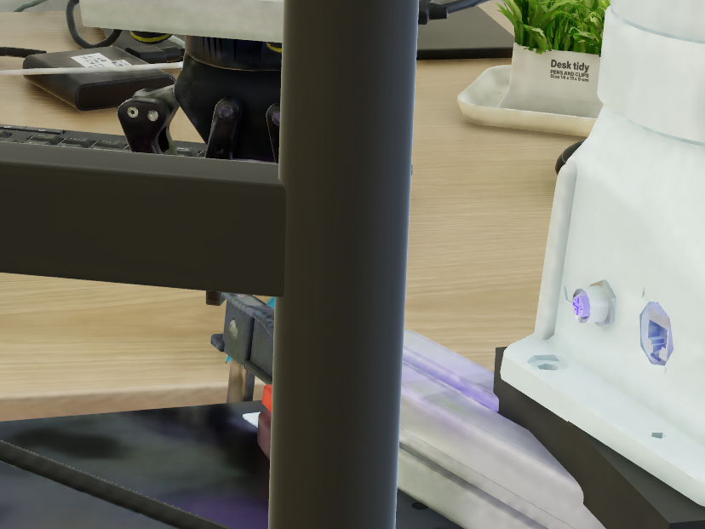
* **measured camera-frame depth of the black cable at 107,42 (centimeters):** 185.9
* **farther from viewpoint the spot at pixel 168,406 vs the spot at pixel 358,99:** spot at pixel 168,406
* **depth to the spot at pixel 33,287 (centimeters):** 141.8
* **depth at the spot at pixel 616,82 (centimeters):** 103.4
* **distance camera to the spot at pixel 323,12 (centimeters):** 56.0
